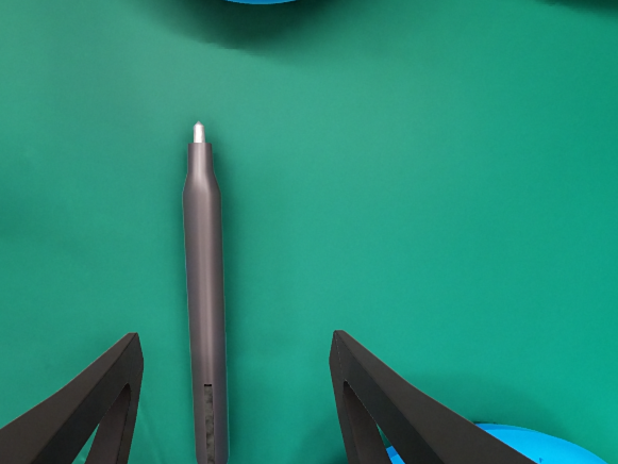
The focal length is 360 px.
Query: What's the distance to pixel (140, 373) from the camera position?
Result: ~99mm
Query: How much distance separates the camera from pixel (119, 406)?
Result: ~86mm
Query: Quick sanity check: pixel (219, 236) more than 200mm out from the camera? Write 1 for yes and 0 for no.
Result: 0
